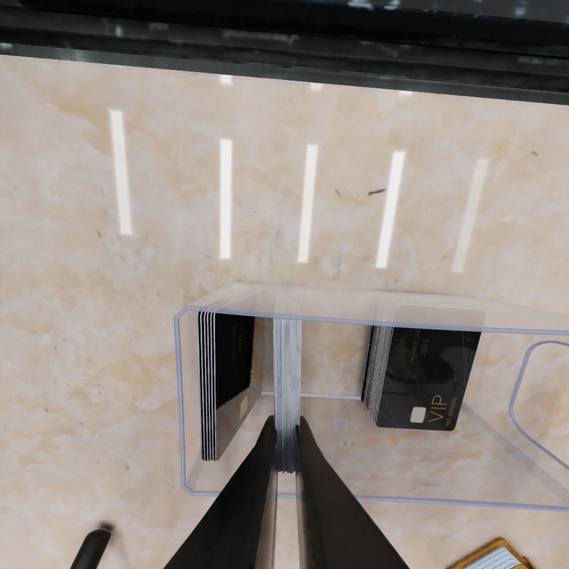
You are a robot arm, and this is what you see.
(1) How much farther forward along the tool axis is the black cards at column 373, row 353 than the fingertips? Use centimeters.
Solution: 2.5
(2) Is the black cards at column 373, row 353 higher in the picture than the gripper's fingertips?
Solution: yes
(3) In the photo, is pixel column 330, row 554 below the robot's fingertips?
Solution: yes
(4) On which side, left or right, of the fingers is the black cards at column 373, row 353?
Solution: right
